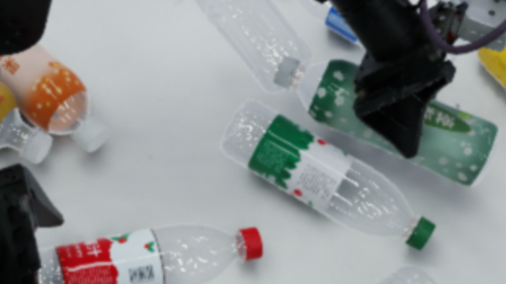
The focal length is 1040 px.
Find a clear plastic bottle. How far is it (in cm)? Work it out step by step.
Location: (337, 171)
Opposite edges: (231, 121), (416, 232)
Size in the image = √((416 − 231)² + (232 − 121)²) = 216 px
True size ≈ 21.2 cm
Depth = focal length × true size ÷ size in the image = 1040 × 21.2 ÷ 216 = 102.1 cm
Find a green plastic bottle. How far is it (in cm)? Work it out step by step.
Location: (443, 148)
Opposite edges: (442, 177), (468, 113)
Size in the image = √((468 − 442)² + (177 − 113)²) = 69 px
True size ≈ 6.6 cm
Depth = focal length × true size ÷ size in the image = 1040 × 6.6 ÷ 69 = 99.5 cm
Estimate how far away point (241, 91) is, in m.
1.099
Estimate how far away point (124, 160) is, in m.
1.044
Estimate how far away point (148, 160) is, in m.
1.048
